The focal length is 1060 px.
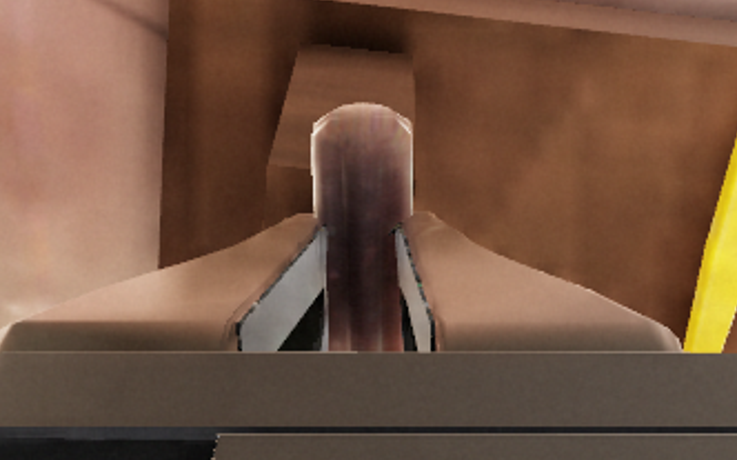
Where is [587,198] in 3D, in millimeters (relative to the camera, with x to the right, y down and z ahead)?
(52, -7, 250)

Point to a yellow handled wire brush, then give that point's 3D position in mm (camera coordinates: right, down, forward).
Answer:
(722, 267), at (85, 9, 251)

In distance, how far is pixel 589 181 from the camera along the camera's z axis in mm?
248

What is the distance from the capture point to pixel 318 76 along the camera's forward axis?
21.7 cm

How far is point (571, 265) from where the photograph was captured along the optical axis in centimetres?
25.9

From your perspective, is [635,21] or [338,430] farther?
[635,21]

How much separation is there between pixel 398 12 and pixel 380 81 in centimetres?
2.1

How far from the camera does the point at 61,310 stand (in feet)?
0.295

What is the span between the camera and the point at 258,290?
0.099 m

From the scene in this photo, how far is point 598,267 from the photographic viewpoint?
25.9cm

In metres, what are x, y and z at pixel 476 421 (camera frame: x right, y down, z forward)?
(0.007, 0.013, 0.071)

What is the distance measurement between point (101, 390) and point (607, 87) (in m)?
0.183

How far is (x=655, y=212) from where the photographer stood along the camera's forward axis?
251mm

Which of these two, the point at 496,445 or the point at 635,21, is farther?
the point at 635,21

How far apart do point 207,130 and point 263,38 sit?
0.026 m

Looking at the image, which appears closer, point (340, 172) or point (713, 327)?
point (340, 172)

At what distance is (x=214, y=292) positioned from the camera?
0.097 m

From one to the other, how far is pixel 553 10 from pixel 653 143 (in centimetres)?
3.9
